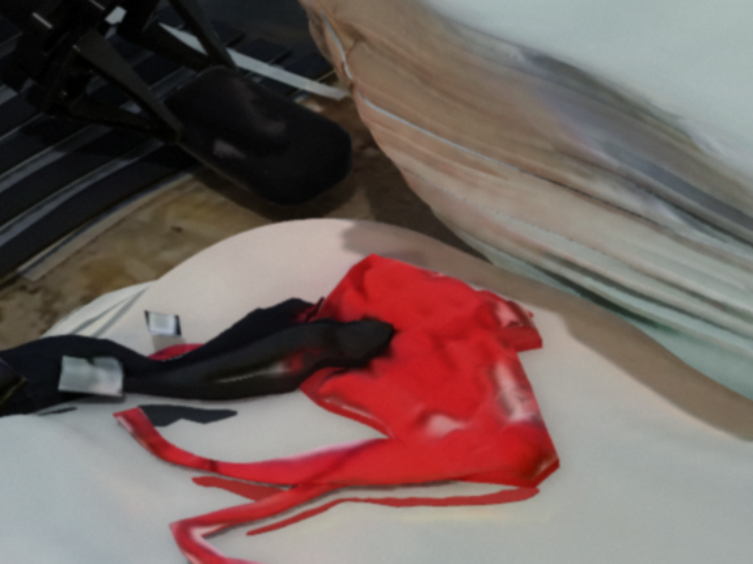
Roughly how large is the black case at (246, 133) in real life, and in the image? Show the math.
Physical span ≈ 11.3 cm
Opposite edges: (167, 93), (340, 181)
Span in the image = √((340 - 167)² + (181 - 93)²) = 194 px
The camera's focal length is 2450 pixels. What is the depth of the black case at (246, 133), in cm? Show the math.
Distance from the camera = focal length · physical span / span in the image = 2450 · 11.3 / 194 = 142.7 cm
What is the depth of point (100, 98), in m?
1.444
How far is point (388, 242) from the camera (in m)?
1.228
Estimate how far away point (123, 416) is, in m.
1.121
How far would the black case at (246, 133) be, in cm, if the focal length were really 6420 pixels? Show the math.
Distance from the camera = focal length · physical span / span in the image = 6420 · 11.3 / 194 = 373.9 cm
